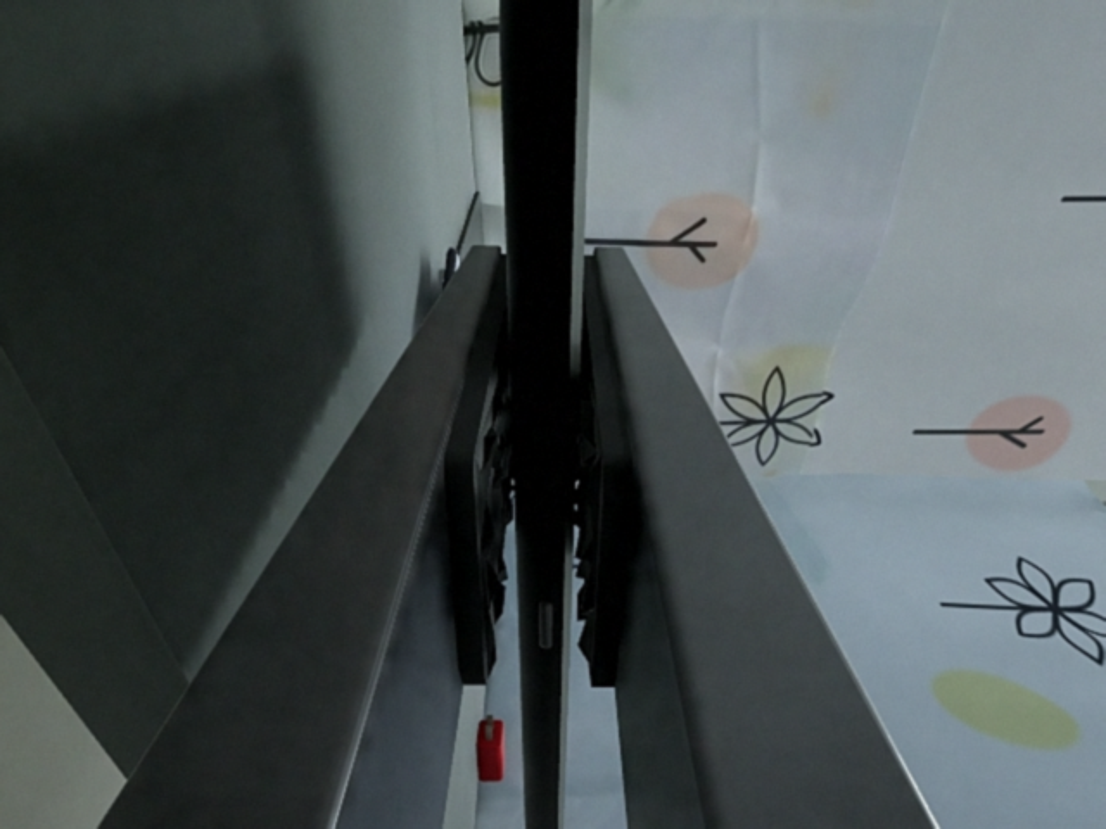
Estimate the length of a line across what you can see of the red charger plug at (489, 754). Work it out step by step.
Physical size ≈ 6.7 cm
Edge pixels: (489, 715), (489, 782)
Apparent size = 782 - 715 = 67 px
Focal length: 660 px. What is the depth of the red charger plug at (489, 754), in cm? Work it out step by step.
Distance from the camera = focal length · physical size / apparent size = 660 · 6.7 / 67 = 66.0 cm
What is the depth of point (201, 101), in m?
0.144
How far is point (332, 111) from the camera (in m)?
0.231
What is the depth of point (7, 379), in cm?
9.4
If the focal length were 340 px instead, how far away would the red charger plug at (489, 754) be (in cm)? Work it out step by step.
Distance from the camera = focal length · physical size / apparent size = 340 · 6.7 / 67 = 34.0 cm
